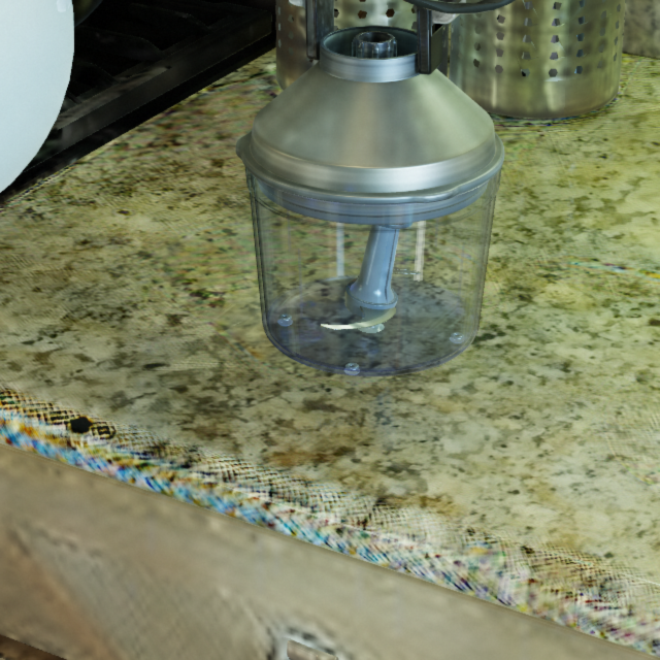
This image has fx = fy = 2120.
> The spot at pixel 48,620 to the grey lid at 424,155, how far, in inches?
13.4 inches
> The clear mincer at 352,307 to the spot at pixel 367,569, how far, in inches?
5.3 inches
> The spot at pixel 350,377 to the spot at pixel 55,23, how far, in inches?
21.4 inches
